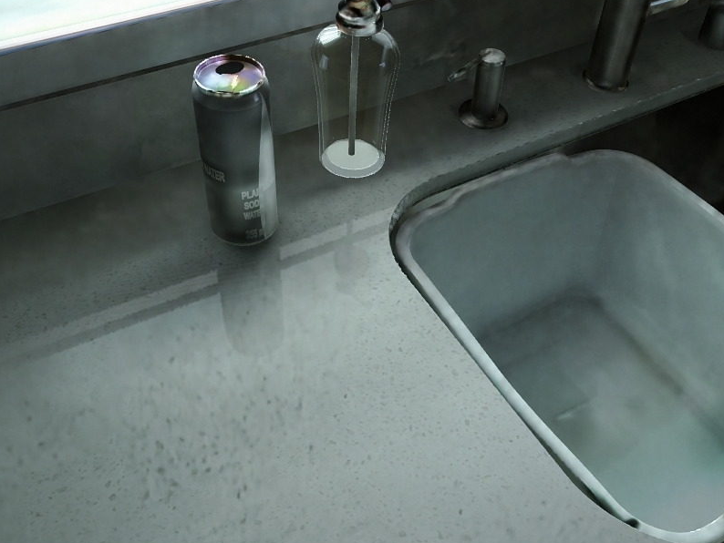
### What's the distance between the tall can at x=239, y=123 and the point at x=672, y=205? Measure in mm. Format: JSON
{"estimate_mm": 464}

### Range to the tall can at x=239, y=123? Measure in mm. Format: JSON
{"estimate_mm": 588}

### Please estimate how far the point at x=140, y=475 lies from the clear soap bottle at x=346, y=99. Measure in mm. Format: JSON
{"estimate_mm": 347}

### Out of the clear soap bottle at x=346, y=99 and the point at x=672, y=205, which one is the farther away? Format: JSON
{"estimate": "point at x=672, y=205"}

### Find the distance between the point at x=354, y=25 and the camera. Measure in mm. Format: JSON
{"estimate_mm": 655}

### how far apart the point at x=301, y=320 and the point at x=233, y=405
Measure in mm. Format: JSON
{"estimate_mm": 92}

### The point at x=472, y=538 — depth? Measure in mm. Format: JSON
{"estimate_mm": 512}

### Estimate the distance from the camera to the point at x=233, y=405. Measure in mm. Format: JSON
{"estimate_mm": 574}

